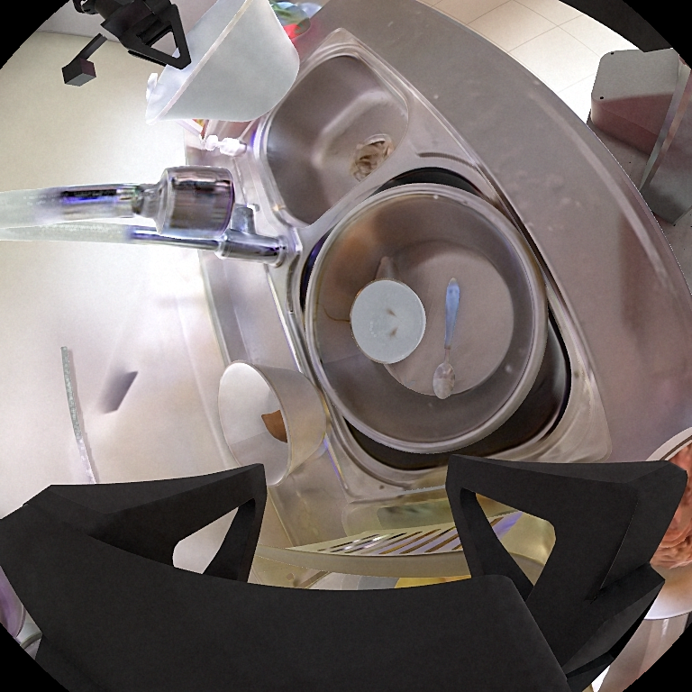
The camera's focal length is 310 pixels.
How far is it, along the gripper's heading, from the fingertips to pixel (425, 385)? Answer in centimeters. Tell me briefly.
Roughly 31 cm ahead of the tips.
Where do I need to move, side to side and up and down, to be pointing at pixel (111, 216)? Answer in centimeters. Answer in a sentence.
The offset is 16 cm left and 12 cm up.
does the blue handled spoon at (442, 391) fall within 50 cm of gripper tips
Answer yes or no.
Yes
